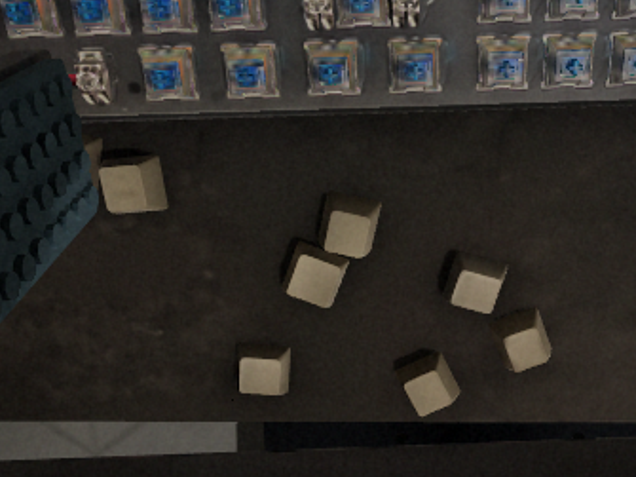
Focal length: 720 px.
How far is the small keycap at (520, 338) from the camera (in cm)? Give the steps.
True size ≈ 1.8 cm
Opposite edges: (512, 315), (530, 366)
Apparent size = √((530 - 512)² + (366 - 315)²) = 54 px
Distance from the camera = focal length × true size / apparent size = 720 × 1.8 / 54 = 24.0 cm
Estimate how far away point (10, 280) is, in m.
0.078
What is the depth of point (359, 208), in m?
0.236
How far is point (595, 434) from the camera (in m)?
0.763
